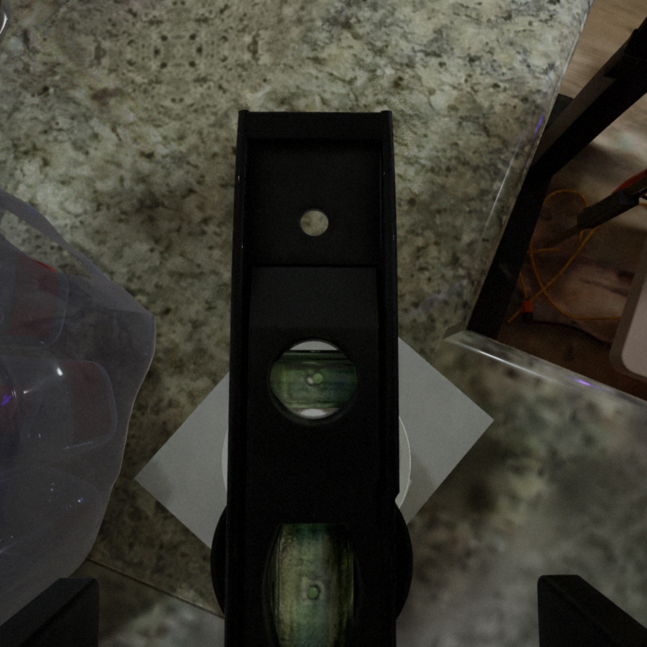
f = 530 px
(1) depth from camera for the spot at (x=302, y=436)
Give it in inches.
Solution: Estimated at 4.7 in.
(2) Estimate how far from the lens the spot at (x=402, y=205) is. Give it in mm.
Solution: Approximately 387 mm.
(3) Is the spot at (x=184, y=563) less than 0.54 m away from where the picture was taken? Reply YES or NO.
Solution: YES
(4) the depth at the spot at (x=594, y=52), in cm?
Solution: The camera is 131.1 cm from the spot at (x=594, y=52).
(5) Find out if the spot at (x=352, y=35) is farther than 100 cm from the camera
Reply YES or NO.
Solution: NO
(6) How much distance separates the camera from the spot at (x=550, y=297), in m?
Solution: Roughly 1.252 m from the viewpoint.
